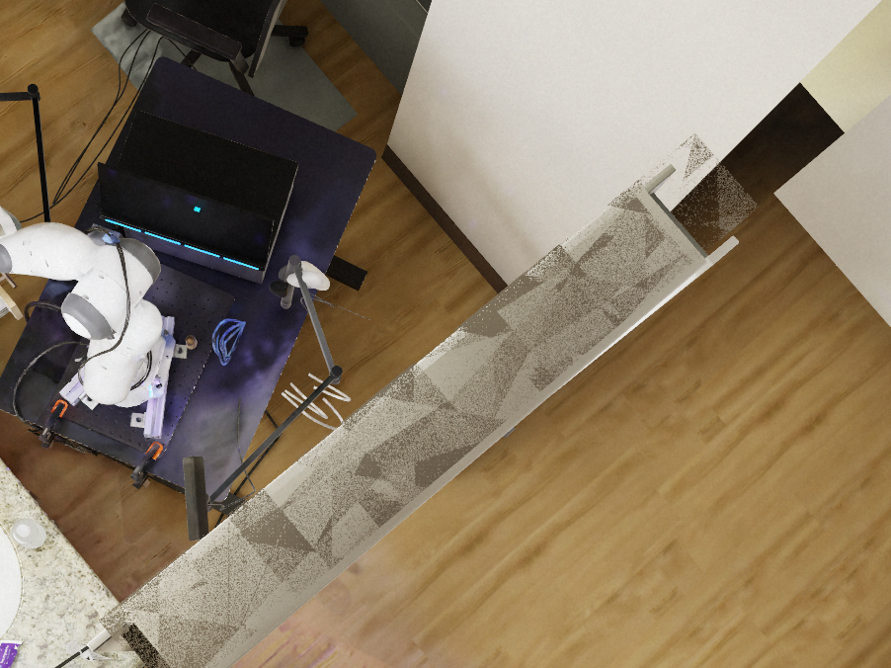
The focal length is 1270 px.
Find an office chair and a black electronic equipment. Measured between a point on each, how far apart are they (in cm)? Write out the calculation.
Office chair: at (222, 21), depth ~ 359.3 cm
Black electronic equipment: at (174, 195), depth ~ 290.8 cm
Offset in the image plane ~ 62.3 cm
Depth offset = 359.3 - 290.8 = 68.5 cm
Distance = sqrt(offset in the image plane**2 + depth offset**2) = sqrt(62.3**2 + 68.5**2) = 92.6 cm
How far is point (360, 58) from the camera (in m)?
4.140
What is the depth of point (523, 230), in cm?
360.0
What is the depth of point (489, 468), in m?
3.965
